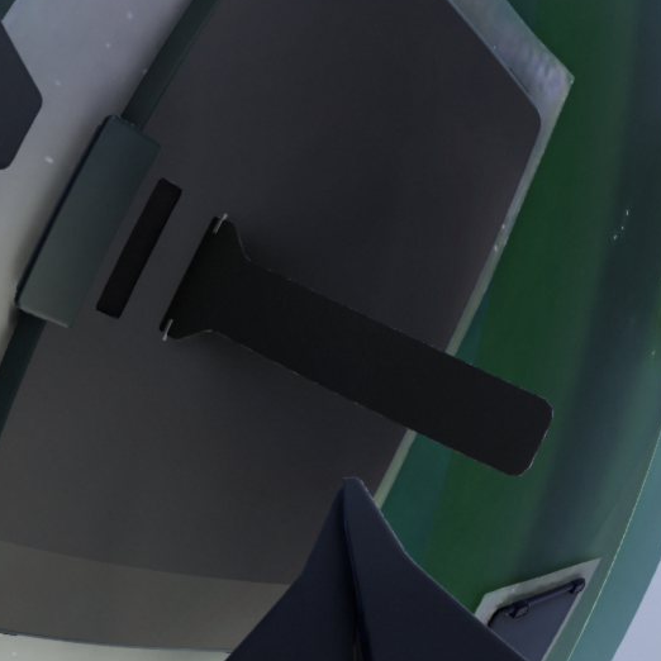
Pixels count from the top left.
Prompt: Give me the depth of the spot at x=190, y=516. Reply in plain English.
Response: From the lens, the spot at x=190, y=516 is about 22.7 cm away.

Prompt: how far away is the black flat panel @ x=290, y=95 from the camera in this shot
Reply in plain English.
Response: In camera coordinates, the black flat panel @ x=290, y=95 has a depth of 20.2 cm.

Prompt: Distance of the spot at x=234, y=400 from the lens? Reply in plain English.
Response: The spot at x=234, y=400 is at a depth of 22.5 cm.

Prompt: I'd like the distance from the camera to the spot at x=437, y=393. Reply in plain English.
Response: Measured from the camera, the spot at x=437, y=393 is 18.2 cm away.

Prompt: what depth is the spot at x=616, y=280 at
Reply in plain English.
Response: From the viewpoint of this photo, the spot at x=616, y=280 is 44.0 cm away.

